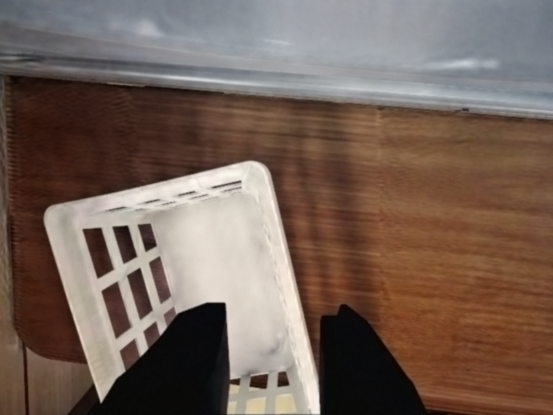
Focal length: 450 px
Question: Which would the camera see as farther away: the white plastic basket at (230, 268) or the surface at (332, 323)?
Answer: The white plastic basket at (230, 268)

Question: For this image, is the surface at (269, 376) less than 30 inches away from the camera?
Answer: Yes

Question: Estimate the true distance between the surface at (328, 262) and the white plastic basket at (230, 268).
Answer: 2.2 inches

Question: I'm wondering how far the surface at (96, 362) is from the surface at (332, 323).
Answer: 5.8 inches

Question: Measure how far the surface at (269, 376) and the surface at (113, 243) are from each other.
Answer: 4.6 inches

Question: Between the surface at (410, 65) and the surface at (494, 165), how far is it?
Answer: 4.3 inches

Question: The surface at (410, 65) nearer to the lens than the surface at (494, 165)?
Answer: Yes

